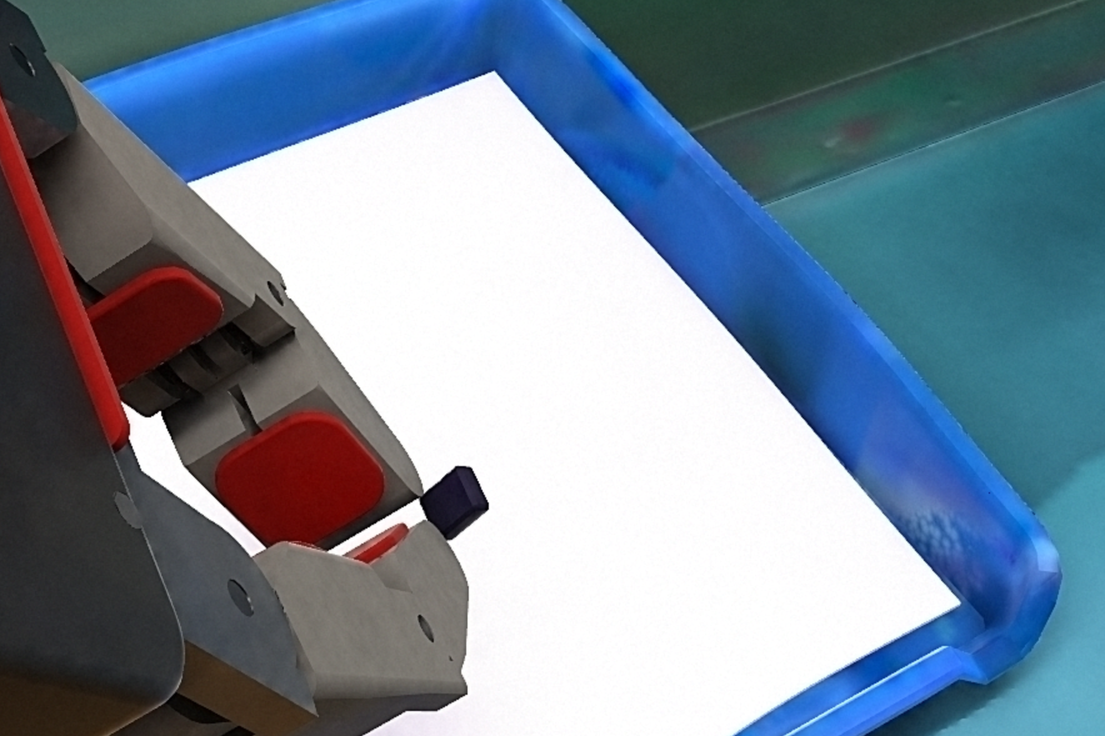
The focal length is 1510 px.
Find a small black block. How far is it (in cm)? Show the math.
Location: (459, 501)
Edge pixels: (438, 481), (473, 522)
Apparent size = sqrt((473 - 438)**2 + (522 - 481)**2) = 54 px
Physical size ~ 1.2 cm
Distance from the camera = focal length * physical size / apparent size = 1510 * 1.2 / 54 = 33.6 cm
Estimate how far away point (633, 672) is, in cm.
41.4
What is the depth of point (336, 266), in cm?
48.8
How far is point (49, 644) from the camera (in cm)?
15.1
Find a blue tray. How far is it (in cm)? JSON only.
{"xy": [261, 93], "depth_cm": 50.4}
